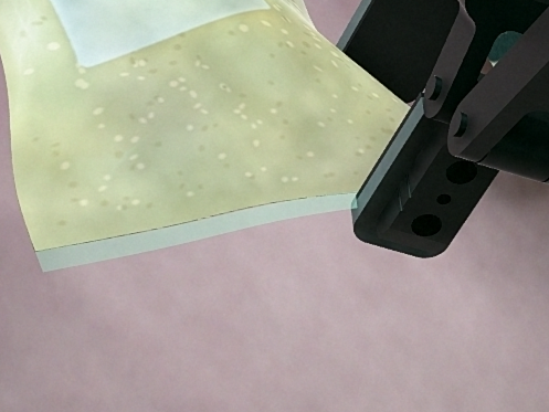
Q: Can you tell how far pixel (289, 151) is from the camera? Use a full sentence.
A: From the viewpoint of this photo, pixel (289, 151) is 45.6 cm away.
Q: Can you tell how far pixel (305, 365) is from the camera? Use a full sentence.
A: From the viewpoint of this photo, pixel (305, 365) is 62.7 cm away.
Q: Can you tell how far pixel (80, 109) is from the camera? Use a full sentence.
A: From the viewpoint of this photo, pixel (80, 109) is 43.4 cm away.
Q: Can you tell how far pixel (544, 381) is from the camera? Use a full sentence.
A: From the viewpoint of this photo, pixel (544, 381) is 69.3 cm away.
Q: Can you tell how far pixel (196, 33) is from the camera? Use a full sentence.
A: From the viewpoint of this photo, pixel (196, 33) is 45.8 cm away.
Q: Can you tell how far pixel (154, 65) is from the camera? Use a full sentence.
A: From the viewpoint of this photo, pixel (154, 65) is 44.8 cm away.
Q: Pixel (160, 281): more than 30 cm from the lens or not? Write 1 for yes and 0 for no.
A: 1
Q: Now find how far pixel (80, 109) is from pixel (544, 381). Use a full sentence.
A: distance from pixel (544, 381) to pixel (80, 109) is roughly 29.8 cm
